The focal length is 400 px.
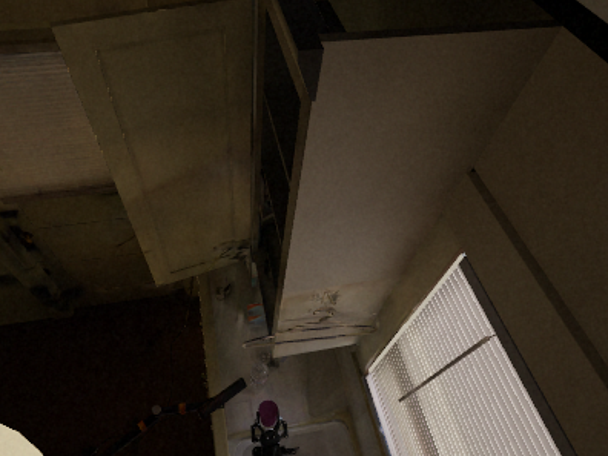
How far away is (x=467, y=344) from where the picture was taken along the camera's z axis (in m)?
0.869

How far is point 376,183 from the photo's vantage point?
75.6 centimetres

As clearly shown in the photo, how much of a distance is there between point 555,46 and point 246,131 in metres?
0.727

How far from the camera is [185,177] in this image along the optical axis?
115.6 centimetres

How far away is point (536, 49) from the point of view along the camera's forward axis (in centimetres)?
59.1

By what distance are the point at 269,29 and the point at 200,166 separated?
0.487 m

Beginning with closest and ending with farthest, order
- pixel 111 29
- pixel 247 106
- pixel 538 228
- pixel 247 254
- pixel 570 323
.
1. pixel 570 323
2. pixel 538 228
3. pixel 111 29
4. pixel 247 106
5. pixel 247 254

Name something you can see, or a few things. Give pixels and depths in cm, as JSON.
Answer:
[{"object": "window blind", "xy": [450, 421], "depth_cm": 97.3}, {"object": "cabinet door", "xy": [172, 109], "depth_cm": 95.4}]

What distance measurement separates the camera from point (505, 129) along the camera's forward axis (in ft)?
2.276

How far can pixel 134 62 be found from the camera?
81.8 centimetres

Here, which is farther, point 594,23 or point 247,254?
point 247,254

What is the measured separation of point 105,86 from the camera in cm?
82.4

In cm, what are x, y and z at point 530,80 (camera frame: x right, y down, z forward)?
(33.0, -22.0, 63.2)

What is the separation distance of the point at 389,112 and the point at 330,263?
439 millimetres

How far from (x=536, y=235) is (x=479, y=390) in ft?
1.175

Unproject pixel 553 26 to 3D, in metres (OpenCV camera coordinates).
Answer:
(0.326, -0.269, 0.567)

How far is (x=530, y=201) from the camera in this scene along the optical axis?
66.8 centimetres

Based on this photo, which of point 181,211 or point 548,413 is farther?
point 181,211
